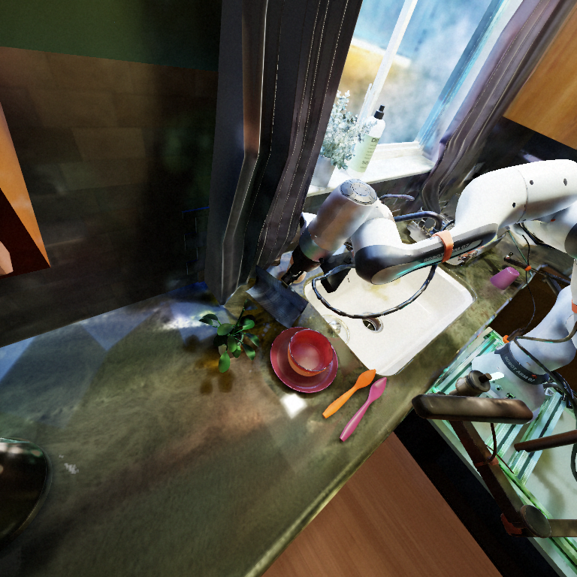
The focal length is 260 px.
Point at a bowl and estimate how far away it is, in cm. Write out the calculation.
Pixel: (306, 346)
Edge pixels: (289, 350), (333, 350)
Size in pixels = 333 - 289 = 44 px
Actual size ≈ 11.8 cm
Distance = focal length · actual size / size in pixels = 260 · 11.8 / 44 = 69.7 cm
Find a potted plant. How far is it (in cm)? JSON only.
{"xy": [339, 128], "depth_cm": 69.3}
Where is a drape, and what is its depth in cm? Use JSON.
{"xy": [521, 49], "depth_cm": 90.7}
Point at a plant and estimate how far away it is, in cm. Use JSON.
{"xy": [231, 338], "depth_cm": 60.9}
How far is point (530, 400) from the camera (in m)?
0.783
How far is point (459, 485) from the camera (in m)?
1.004
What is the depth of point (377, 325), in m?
1.207
